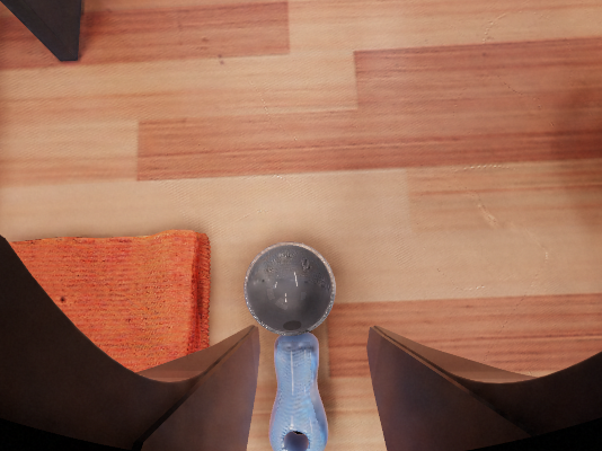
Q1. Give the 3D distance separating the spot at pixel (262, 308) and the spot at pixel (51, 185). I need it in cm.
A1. 11.6 cm.

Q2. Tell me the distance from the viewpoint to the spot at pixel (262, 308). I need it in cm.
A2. 17.1 cm.

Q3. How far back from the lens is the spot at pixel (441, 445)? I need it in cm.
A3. 7.1 cm.

